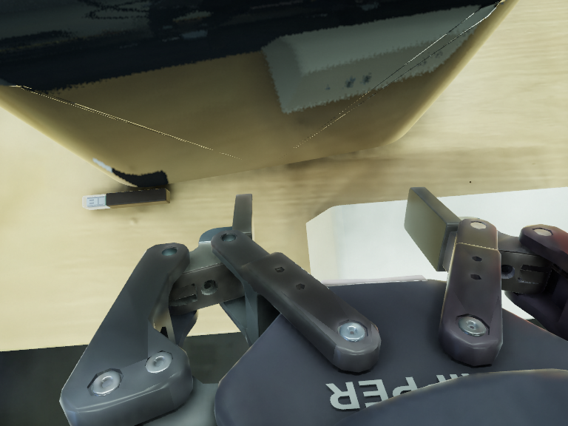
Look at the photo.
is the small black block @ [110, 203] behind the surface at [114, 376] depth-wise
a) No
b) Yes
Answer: b) Yes
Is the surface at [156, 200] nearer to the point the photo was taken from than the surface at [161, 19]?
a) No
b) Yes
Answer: a) No
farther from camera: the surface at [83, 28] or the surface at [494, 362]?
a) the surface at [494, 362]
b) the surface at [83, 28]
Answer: b) the surface at [83, 28]
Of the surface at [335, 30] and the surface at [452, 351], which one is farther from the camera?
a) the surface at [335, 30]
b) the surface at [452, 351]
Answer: a) the surface at [335, 30]
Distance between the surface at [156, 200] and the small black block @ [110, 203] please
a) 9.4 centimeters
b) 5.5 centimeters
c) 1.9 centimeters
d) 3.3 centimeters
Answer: d) 3.3 centimeters
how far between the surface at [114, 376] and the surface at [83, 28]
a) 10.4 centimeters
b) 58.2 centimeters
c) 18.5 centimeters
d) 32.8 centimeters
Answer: a) 10.4 centimeters
